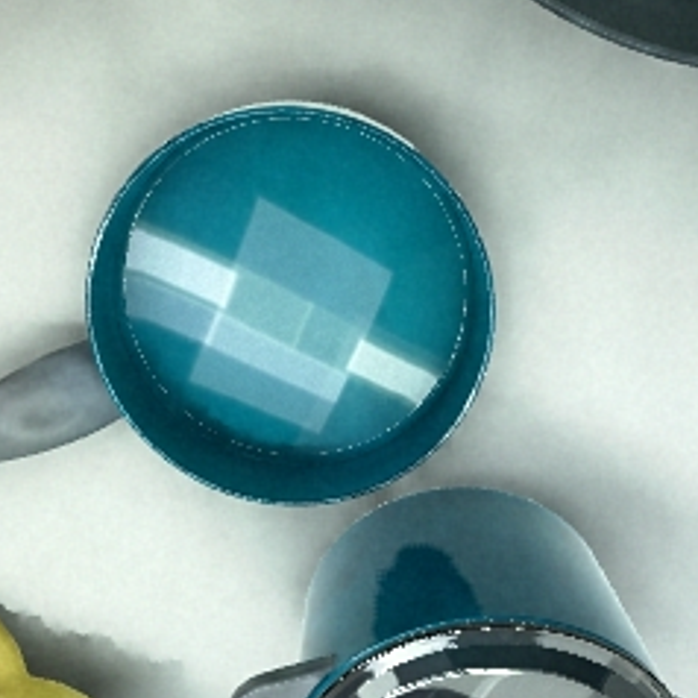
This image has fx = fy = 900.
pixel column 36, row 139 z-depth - 263 mm
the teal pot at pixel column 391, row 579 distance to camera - 249 mm
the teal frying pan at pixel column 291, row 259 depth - 271 mm
